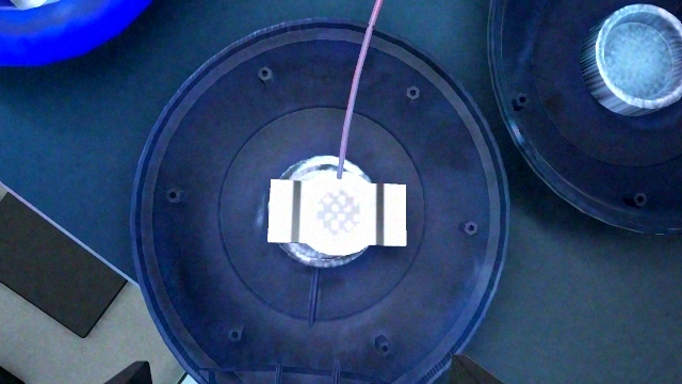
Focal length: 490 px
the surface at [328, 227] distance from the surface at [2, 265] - 691 millimetres
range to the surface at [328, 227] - 140 millimetres
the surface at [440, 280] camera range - 150 millimetres
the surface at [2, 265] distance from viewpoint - 657 millimetres
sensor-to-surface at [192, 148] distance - 144 millimetres
